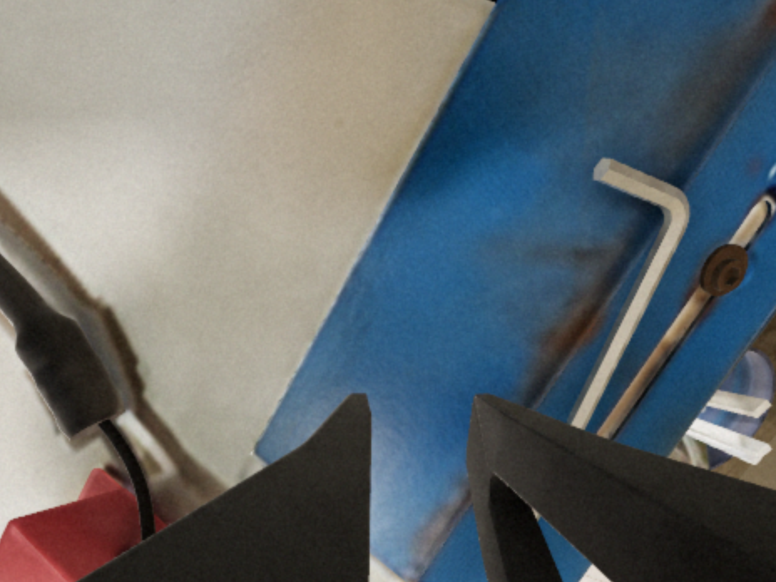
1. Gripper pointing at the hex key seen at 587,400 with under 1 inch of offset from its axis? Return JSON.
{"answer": false}
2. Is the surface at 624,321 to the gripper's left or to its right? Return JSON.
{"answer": "right"}
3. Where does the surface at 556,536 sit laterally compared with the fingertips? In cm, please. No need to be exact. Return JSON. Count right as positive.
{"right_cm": 5}
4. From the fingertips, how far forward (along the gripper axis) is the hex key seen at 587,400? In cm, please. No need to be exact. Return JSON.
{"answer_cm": 5}
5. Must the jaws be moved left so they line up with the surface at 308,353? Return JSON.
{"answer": true}
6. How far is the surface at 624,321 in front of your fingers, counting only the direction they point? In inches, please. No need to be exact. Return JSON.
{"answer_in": 2}
